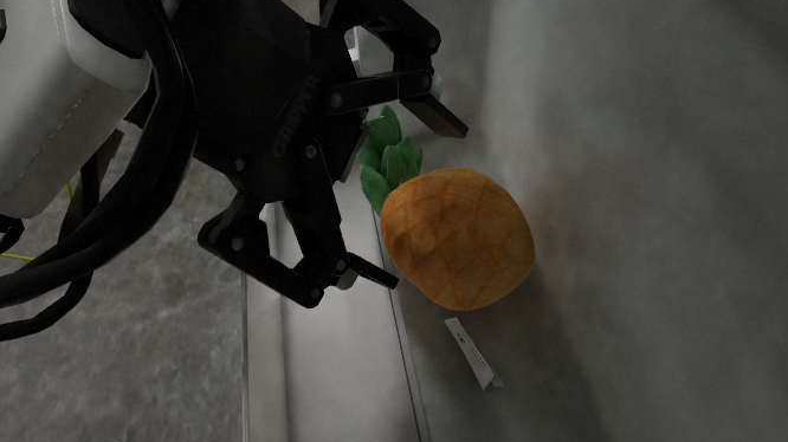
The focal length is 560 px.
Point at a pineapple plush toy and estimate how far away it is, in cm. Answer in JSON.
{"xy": [470, 223], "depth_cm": 30.7}
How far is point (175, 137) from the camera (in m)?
0.107
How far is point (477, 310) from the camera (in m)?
0.363
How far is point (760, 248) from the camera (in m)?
0.160
